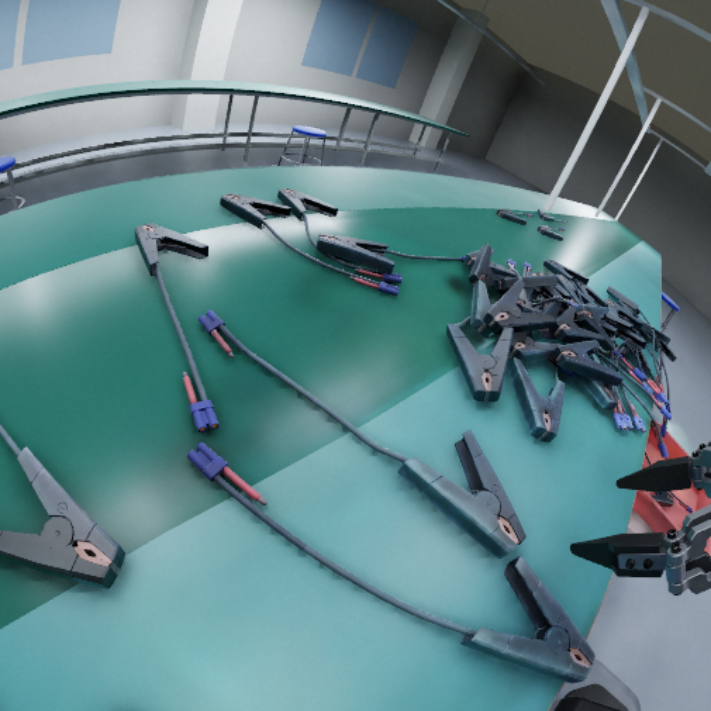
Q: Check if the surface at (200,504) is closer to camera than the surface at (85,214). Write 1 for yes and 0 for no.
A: 1
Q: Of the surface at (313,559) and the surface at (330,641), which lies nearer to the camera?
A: The surface at (330,641)
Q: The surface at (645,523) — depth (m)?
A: 0.654m
